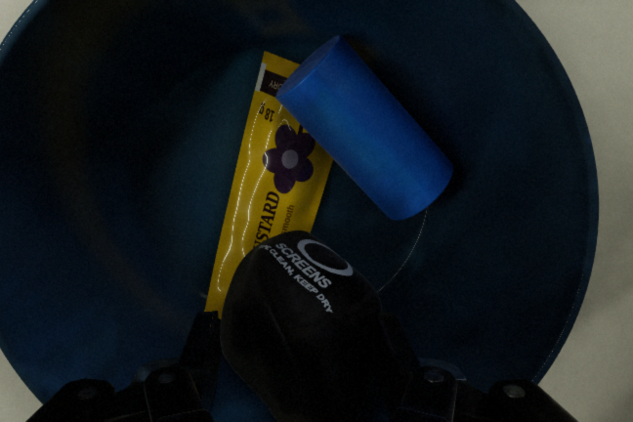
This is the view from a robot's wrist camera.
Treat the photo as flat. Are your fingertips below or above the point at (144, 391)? Above.
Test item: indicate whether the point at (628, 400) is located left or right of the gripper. Right.
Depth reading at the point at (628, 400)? 240 mm.
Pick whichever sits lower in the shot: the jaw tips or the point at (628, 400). The point at (628, 400).
